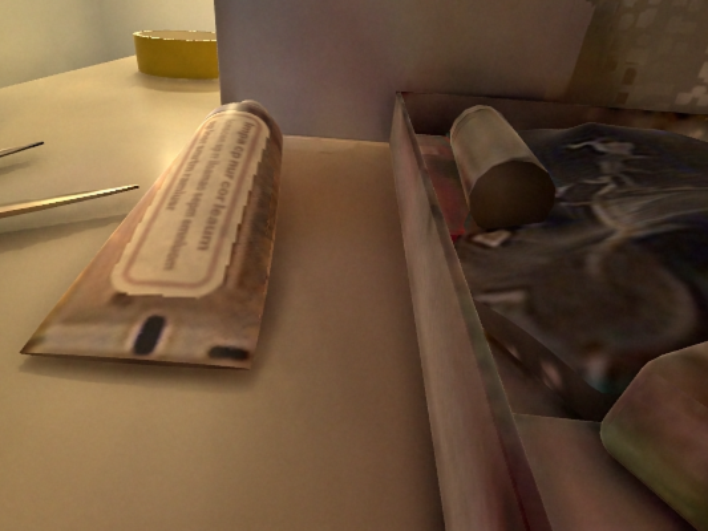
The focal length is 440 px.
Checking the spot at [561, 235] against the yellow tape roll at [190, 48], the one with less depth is the spot at [561, 235].
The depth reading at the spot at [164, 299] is 8.0 centimetres.
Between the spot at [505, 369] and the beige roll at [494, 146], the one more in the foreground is the spot at [505, 369].
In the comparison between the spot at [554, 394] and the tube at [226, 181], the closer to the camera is the spot at [554, 394].
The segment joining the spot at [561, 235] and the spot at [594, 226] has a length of 0.7 centimetres.
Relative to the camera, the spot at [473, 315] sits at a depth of 5.5 centimetres.
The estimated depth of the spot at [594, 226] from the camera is 9.7 centimetres.
